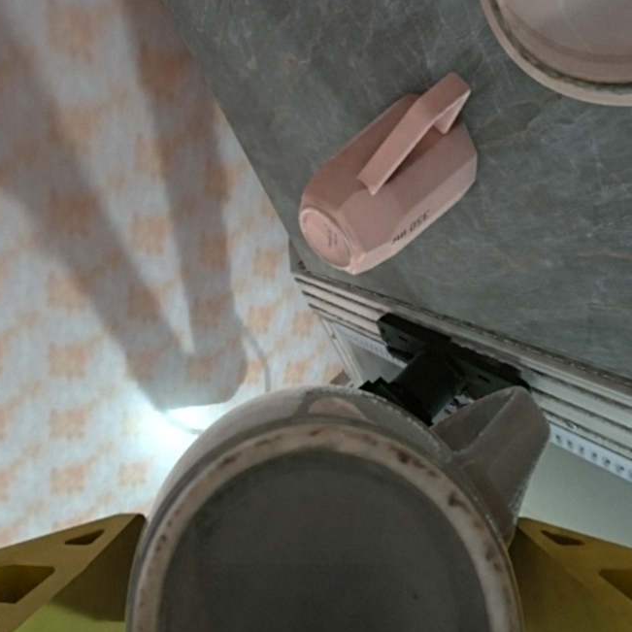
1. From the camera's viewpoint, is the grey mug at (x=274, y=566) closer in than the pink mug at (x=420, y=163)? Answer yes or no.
yes
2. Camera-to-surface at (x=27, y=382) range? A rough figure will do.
around 21 inches
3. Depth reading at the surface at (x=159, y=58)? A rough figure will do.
around 21 inches
